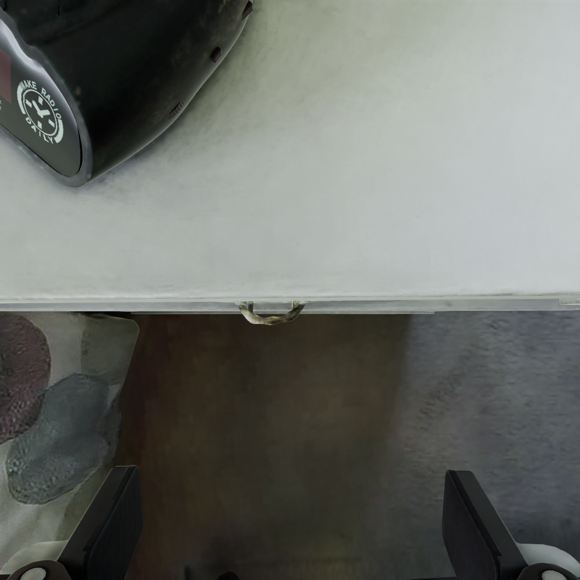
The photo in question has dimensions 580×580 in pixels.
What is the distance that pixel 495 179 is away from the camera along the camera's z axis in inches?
7.01

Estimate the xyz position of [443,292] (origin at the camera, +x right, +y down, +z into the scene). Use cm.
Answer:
(5.4, 0.1, 17.6)

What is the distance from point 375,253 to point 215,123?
0.240 ft

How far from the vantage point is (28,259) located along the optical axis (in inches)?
7.00

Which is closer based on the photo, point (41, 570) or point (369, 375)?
point (41, 570)

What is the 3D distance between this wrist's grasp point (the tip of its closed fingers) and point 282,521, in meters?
0.763

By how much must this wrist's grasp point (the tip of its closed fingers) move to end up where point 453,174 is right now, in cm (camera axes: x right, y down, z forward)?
(5.7, -9.7, 2.2)

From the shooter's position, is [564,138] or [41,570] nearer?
[41,570]

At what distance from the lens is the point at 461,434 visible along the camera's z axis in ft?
2.782

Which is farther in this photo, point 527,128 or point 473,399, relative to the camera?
point 473,399

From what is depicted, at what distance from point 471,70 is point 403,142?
0.118 feet

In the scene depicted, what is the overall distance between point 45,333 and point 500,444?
71.9cm

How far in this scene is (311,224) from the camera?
178 millimetres

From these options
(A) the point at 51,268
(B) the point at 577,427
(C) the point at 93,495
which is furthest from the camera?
(B) the point at 577,427

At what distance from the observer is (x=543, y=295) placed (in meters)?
0.177

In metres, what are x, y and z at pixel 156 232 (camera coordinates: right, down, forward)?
(-0.047, -0.020, 0.178)

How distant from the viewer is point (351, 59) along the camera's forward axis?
0.593 ft

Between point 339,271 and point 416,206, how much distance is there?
0.116 ft

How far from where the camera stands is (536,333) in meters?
0.854

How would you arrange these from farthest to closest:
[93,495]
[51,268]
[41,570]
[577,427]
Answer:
1. [577,427]
2. [93,495]
3. [51,268]
4. [41,570]

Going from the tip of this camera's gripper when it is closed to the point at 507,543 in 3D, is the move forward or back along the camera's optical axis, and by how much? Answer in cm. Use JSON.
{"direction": "back", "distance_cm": 4.6}

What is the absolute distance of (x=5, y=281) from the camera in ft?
0.582

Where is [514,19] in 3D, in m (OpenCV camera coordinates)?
(0.081, -0.097, 0.181)

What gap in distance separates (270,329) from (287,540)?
354 mm

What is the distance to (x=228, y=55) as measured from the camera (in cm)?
18.1

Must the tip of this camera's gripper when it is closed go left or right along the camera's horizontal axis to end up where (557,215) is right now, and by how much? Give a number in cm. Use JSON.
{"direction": "right", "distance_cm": 9.3}

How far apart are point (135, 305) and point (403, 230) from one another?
24.8cm
